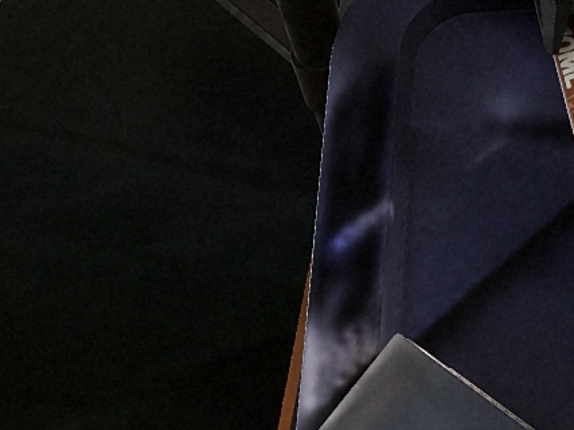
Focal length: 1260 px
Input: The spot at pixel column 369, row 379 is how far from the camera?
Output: 0.647 meters.
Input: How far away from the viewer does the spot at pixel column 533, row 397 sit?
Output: 0.664 meters.
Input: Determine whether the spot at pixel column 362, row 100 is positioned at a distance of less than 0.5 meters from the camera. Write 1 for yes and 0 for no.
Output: 0
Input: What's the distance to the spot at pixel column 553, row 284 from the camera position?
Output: 0.685 meters.
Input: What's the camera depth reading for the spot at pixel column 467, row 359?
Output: 0.682 meters.
